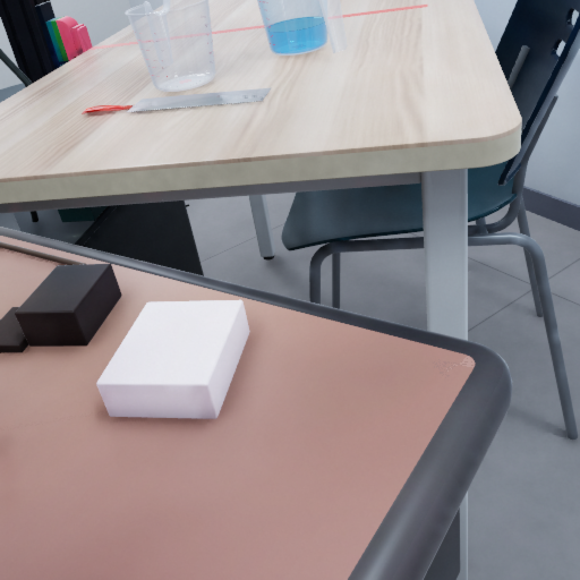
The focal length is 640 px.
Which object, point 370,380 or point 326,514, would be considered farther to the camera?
point 370,380

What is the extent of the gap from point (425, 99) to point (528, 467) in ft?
2.630

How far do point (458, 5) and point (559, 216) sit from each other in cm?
107.7

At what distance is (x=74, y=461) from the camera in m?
0.238

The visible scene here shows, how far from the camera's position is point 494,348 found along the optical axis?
1422 millimetres

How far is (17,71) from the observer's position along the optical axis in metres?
0.906

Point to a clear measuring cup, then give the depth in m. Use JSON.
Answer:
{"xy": [178, 58], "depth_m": 0.703}

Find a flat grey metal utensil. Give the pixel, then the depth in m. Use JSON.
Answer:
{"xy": [219, 96], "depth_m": 0.680}

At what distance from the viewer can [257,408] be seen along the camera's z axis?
24.7 cm

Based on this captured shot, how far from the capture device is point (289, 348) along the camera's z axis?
0.902 feet

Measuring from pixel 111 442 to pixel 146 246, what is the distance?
40.09 inches

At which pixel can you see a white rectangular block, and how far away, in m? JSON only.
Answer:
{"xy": [196, 337], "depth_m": 0.261}

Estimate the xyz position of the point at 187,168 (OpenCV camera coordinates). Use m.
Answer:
(-0.086, -0.102, 0.539)

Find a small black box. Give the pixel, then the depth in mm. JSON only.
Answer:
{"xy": [49, 308], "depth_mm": 294}

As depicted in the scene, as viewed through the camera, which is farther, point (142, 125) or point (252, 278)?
point (252, 278)

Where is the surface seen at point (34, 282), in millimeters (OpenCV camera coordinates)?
(-143, -4, 360)

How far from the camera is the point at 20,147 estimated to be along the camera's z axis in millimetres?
642

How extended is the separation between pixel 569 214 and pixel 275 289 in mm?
840

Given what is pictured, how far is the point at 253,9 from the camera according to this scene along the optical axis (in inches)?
44.39

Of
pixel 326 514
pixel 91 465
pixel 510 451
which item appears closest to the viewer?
pixel 326 514

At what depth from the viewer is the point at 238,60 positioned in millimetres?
818
